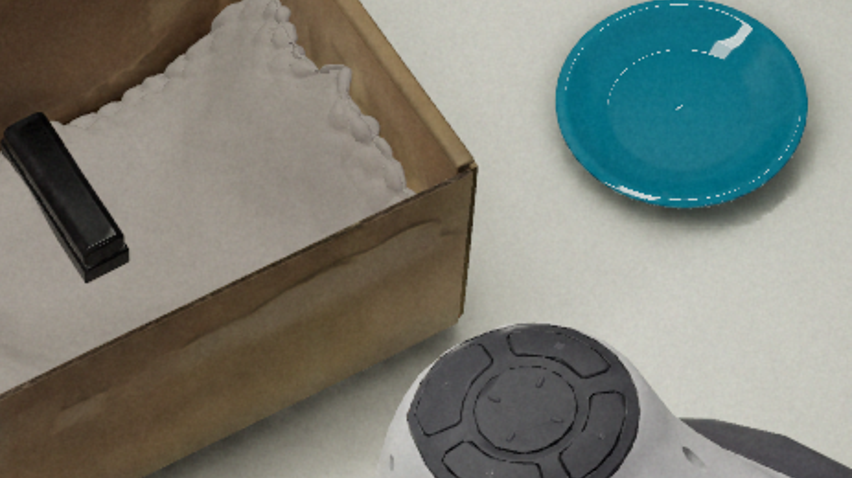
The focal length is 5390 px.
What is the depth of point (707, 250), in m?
2.123
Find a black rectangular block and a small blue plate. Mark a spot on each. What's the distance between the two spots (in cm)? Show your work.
Black rectangular block: pixel (78, 228), depth ≈ 206.7 cm
Small blue plate: pixel (646, 116), depth ≈ 214.5 cm
Difference in the image plane ≈ 23.1 cm
Depth difference = 214.5 − 206.7 = 7.8 cm
Total distance = √(difference in the image plane² + depth difference²) = √(23.1² + 7.8²) = 24.4 cm
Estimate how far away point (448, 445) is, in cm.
163.8
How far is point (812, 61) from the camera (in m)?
2.164
